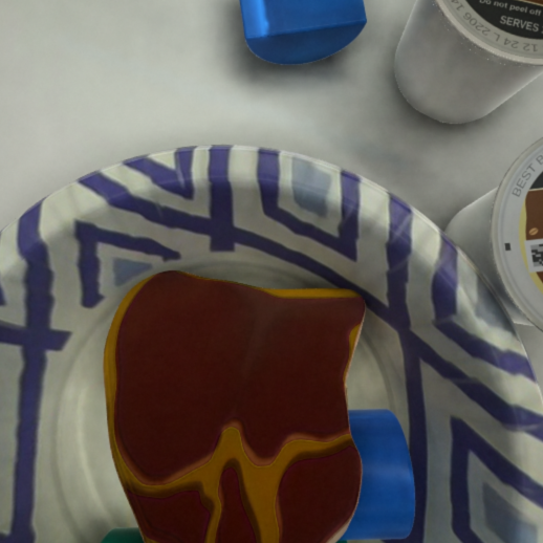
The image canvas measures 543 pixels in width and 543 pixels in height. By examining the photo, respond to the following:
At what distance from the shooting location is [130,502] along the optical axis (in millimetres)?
79

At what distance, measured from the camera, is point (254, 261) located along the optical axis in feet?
0.41

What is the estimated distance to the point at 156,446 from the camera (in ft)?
0.28

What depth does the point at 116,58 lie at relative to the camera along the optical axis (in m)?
0.14

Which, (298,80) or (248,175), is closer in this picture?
(248,175)

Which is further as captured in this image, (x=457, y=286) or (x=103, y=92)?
(x=103, y=92)

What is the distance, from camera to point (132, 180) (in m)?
0.10

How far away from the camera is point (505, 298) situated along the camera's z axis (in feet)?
0.33

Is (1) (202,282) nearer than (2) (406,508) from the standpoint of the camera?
No

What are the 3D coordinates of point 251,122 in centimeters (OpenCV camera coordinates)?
(-0.7, -4.9, 13.8)

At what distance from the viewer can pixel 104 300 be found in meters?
0.12

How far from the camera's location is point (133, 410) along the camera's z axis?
9.2 cm

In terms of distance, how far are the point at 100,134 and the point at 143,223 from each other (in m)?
0.05

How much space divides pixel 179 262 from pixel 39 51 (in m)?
0.09

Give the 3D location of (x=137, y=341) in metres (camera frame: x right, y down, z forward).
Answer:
(-0.033, 0.017, 0.105)

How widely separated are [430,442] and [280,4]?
0.13 m

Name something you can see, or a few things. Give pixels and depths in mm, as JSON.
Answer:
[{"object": "blue block", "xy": [305, 0], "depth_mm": 122}, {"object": "white container", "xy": [468, 40], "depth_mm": 94}]
